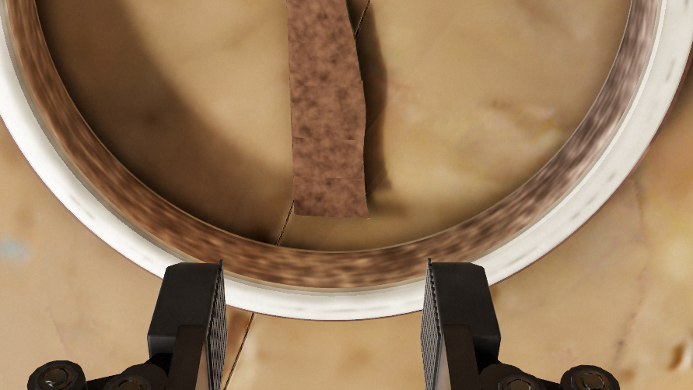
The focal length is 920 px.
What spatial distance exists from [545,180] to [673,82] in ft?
0.136

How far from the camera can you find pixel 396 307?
0.766 ft

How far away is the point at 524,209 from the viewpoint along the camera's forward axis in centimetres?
23.2

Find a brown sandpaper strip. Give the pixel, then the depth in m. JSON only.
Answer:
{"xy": [326, 150], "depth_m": 0.234}

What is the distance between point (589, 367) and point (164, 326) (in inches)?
2.33

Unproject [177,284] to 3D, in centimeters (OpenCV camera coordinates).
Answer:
(-2.5, 1.3, 13.7)

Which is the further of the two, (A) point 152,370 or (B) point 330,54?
(B) point 330,54

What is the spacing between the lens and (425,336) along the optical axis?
5.67 inches

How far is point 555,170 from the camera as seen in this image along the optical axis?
23.3 cm

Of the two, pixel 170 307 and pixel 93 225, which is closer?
pixel 170 307

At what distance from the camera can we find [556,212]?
22.2 centimetres

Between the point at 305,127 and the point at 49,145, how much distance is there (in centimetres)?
6.2

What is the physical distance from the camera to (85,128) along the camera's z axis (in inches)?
9.12

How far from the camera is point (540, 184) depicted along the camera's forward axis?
235 millimetres

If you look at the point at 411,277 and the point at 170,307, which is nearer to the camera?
the point at 170,307

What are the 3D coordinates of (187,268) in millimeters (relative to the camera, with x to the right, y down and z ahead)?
(-24, 11, 140)

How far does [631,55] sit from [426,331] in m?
0.106

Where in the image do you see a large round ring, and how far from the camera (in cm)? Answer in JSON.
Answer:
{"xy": [276, 275], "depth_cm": 23.6}

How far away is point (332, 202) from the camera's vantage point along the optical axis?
9.44 inches
